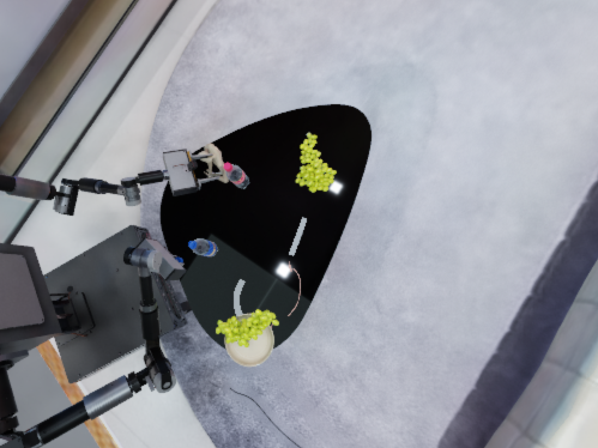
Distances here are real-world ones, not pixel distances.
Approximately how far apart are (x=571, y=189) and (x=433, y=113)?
70.6 cm

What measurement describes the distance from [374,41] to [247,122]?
2.703 ft

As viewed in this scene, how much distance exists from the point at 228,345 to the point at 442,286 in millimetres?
1024

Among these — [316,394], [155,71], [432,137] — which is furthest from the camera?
[155,71]

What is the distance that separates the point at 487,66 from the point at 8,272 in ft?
7.255

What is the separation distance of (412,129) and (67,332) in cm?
185.2

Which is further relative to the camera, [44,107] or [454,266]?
[44,107]

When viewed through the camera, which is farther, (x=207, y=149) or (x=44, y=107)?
(x=44, y=107)

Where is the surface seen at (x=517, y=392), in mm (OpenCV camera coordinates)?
(934, 725, 1640)

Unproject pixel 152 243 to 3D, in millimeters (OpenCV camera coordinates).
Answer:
(-471, 64, 1110)

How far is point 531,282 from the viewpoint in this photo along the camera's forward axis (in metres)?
1.701

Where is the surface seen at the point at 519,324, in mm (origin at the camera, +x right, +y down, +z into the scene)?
(971, 443, 1680)

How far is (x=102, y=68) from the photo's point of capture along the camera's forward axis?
1.958 m

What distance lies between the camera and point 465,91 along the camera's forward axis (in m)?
1.870

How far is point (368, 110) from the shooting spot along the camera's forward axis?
191.1 centimetres

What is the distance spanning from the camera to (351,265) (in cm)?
179.7

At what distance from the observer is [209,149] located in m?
1.382

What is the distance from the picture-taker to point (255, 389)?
175.4cm

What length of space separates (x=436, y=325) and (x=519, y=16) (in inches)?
63.76

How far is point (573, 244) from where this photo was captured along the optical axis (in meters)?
1.707

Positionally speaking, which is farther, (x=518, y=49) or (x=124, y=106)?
(x=124, y=106)

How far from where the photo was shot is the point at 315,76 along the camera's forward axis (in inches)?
77.83

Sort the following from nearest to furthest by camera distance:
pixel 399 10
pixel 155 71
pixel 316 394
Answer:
1. pixel 316 394
2. pixel 399 10
3. pixel 155 71
